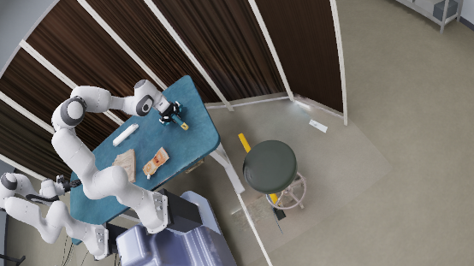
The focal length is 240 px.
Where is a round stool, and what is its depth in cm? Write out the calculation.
Position in the image: (262, 174)
Edges: (252, 188), (297, 168)
Apparent size = √((297 - 252)² + (188 - 168)²) = 49 px
Real size ≈ 26.8 cm
Distance = focal length × real size / apparent size = 240 × 26.8 / 49 = 131.3 cm
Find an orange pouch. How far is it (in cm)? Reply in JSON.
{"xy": [155, 163], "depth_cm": 128.4}
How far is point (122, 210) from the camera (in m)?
1.27
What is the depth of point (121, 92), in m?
1.93
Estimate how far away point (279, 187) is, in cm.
122.6
